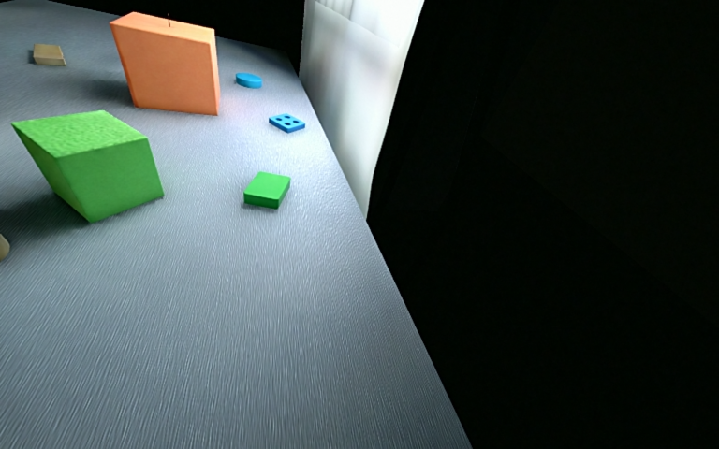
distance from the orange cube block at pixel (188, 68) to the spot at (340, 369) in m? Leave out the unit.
0.42

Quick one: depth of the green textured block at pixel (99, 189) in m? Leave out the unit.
0.20

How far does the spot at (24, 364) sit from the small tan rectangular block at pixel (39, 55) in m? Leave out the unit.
0.50

